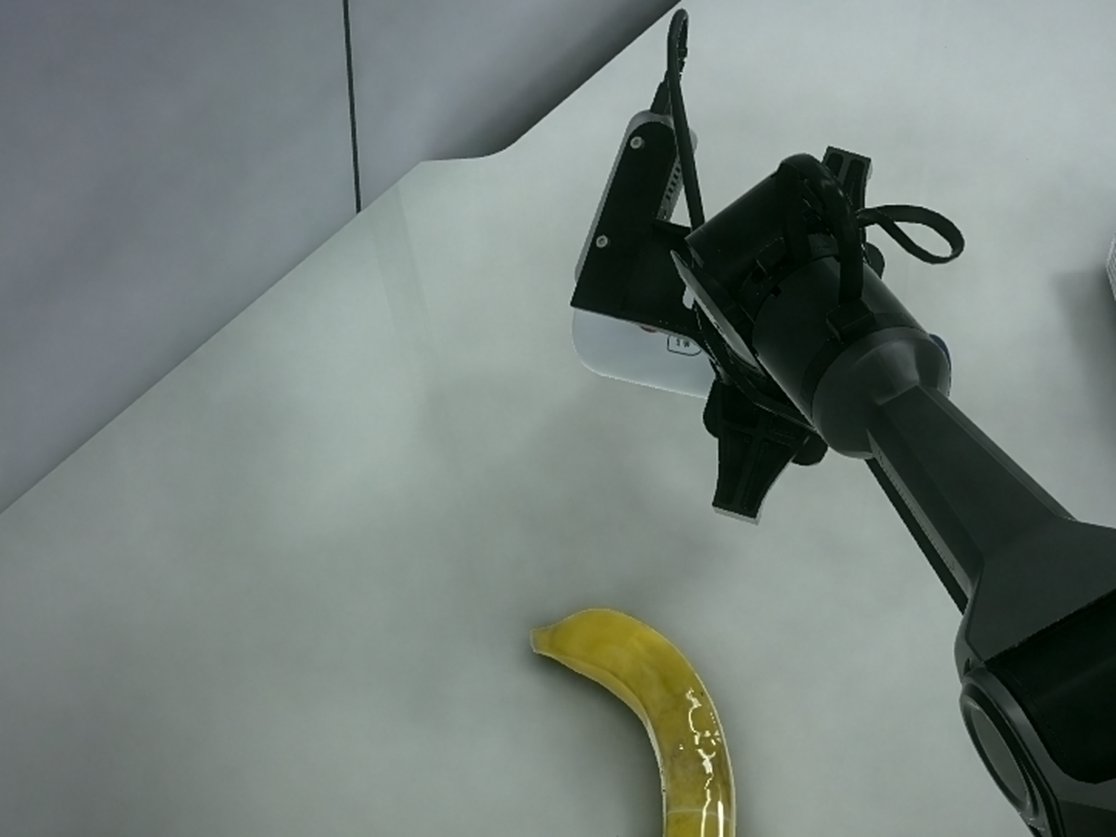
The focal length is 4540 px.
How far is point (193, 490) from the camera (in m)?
2.120
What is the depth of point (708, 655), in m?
2.094
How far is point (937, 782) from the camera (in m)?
2.072
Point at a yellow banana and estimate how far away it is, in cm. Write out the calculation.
Location: (621, 640)
Endpoints: (579, 612), (735, 831)
Size in pixels = √((735 - 579)² + (831 - 612)²) = 269 px
Actual size ≈ 12.6 cm
Depth = focal length · actual size / size in pixels = 4540 · 12.6 / 269 = 212.7 cm
